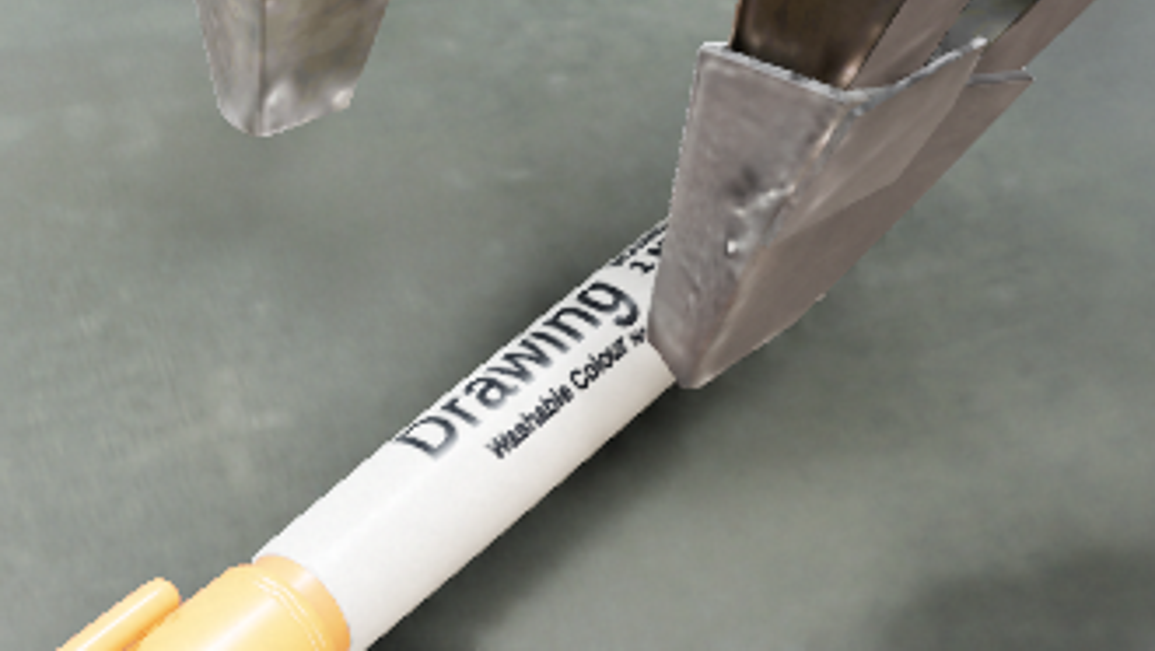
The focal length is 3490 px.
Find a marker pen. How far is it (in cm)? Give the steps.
Pixel: (460, 502)
Edge pixels: (455, 385), (545, 492)
Size in the image = sqrt((545 - 455)^2 + (492 - 385)^2) = 140 px
Physical size: about 1.2 cm
Distance = focal length * physical size / size in the image = 3490 * 1.2 / 140 = 29.9 cm
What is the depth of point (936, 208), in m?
0.344
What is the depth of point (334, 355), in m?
0.323
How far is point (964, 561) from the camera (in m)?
0.306
